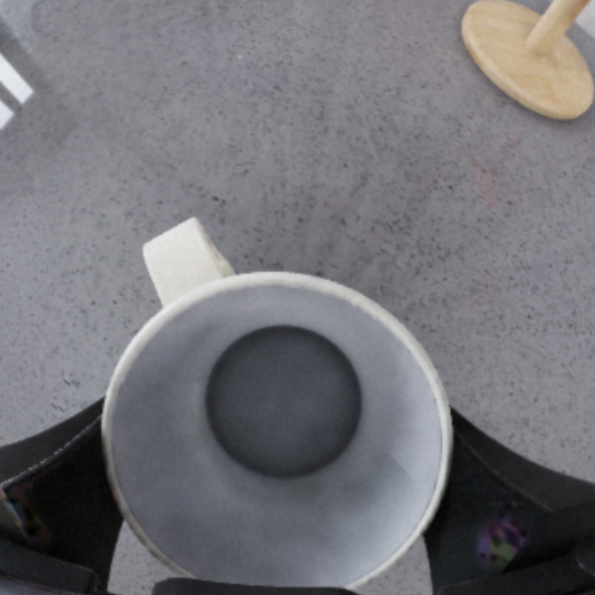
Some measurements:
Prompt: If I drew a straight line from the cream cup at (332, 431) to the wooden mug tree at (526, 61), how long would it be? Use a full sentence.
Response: Measured in 3D, the distance from the cream cup at (332, 431) to the wooden mug tree at (526, 61) is 30.1 cm.

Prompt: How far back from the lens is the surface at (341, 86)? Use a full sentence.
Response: The distance from the camera to the surface at (341, 86) is 22.6 cm.

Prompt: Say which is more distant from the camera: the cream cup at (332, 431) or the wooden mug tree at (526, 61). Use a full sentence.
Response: In terms of distance to the camera, between the cream cup at (332, 431) and the wooden mug tree at (526, 61) the larger belongs to the wooden mug tree.

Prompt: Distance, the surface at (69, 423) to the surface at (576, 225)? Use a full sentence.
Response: The vector from the surface at (69, 423) to the surface at (576, 225) has a length of 30.0 cm.

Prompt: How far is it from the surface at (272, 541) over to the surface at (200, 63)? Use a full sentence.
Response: The actual distance between the surface at (272, 541) and the surface at (200, 63) is close to 27.6 cm.

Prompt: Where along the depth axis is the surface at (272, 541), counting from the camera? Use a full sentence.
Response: The surface at (272, 541) lies at roughly 10.2 cm from the camera.

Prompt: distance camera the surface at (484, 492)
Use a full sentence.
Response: The surface at (484, 492) has a depth from the camera of 6.2 cm.

